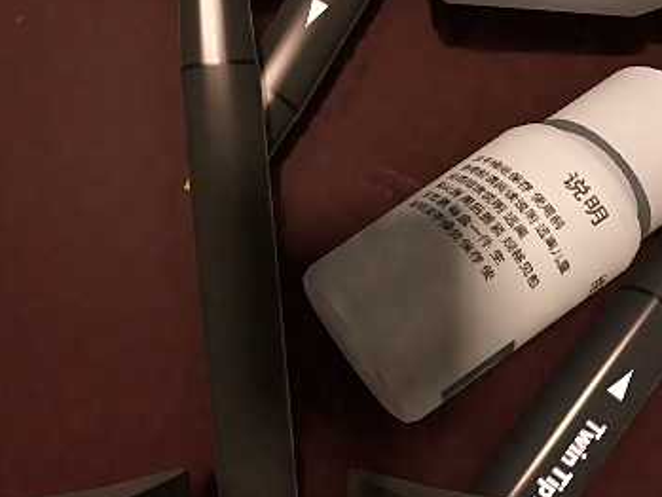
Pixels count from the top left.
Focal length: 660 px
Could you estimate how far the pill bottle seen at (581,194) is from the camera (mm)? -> 117 mm.
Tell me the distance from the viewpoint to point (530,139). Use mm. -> 124 mm.
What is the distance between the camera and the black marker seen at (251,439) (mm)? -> 119 mm.
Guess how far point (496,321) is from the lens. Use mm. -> 115 mm.
